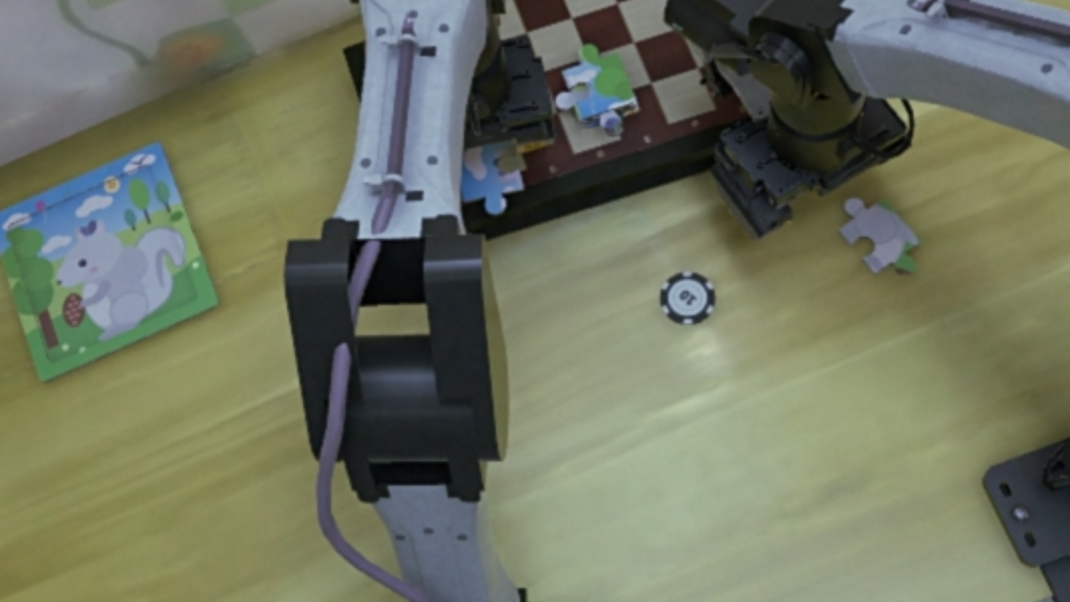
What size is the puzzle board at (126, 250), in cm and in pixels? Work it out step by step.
Real size ≈ 14.9 cm
Edges: (15, 300), (190, 223)
Apparent size = √((190 − 15)² + (300 − 223)²) = 191 px
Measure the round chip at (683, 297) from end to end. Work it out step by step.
Real size ≈ 4.0 cm
Edges: (660, 297), (716, 297)
Apparent size = 716 − 660 = 56 px
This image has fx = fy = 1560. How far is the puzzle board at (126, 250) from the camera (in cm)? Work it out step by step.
Distance from the camera = focal length × real size / apparent size = 1560 × 14.9 / 191 = 121.7 cm
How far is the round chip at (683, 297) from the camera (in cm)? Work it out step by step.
Distance from the camera = focal length × real size / apparent size = 1560 × 4.0 / 56 = 111.4 cm
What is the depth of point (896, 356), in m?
1.092
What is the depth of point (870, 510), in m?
1.057
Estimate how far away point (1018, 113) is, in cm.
74.9
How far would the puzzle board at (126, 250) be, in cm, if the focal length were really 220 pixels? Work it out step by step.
Distance from the camera = focal length × real size / apparent size = 220 × 14.9 / 191 = 17.2 cm
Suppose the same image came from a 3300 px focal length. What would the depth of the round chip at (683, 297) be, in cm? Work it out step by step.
Distance from the camera = focal length × real size / apparent size = 3300 × 4.0 / 56 = 235.7 cm
